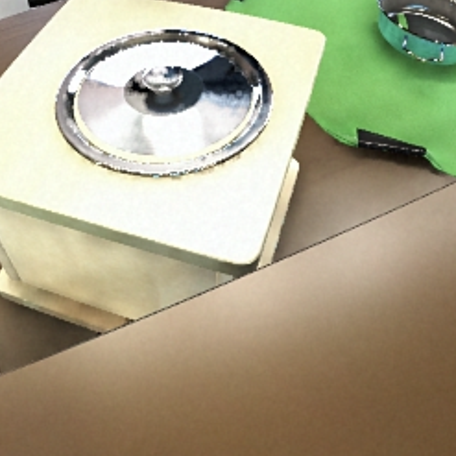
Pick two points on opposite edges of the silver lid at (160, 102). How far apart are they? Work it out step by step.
Physical span ≈ 9.7 cm
Opposite edges: (55, 102), (272, 102)
Span in pixels = 272 − 55 = 217 px
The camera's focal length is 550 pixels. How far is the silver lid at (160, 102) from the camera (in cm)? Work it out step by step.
Distance from the camera = focal length × physical span ÷ span in pixels = 550 × 9.7 ÷ 217 = 24.6 cm
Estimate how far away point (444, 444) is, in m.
0.14
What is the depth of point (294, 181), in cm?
34.7
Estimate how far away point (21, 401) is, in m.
0.15
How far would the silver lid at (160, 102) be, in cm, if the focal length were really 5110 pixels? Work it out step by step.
Distance from the camera = focal length × physical span ÷ span in pixels = 5110 × 9.7 ÷ 217 = 228.4 cm
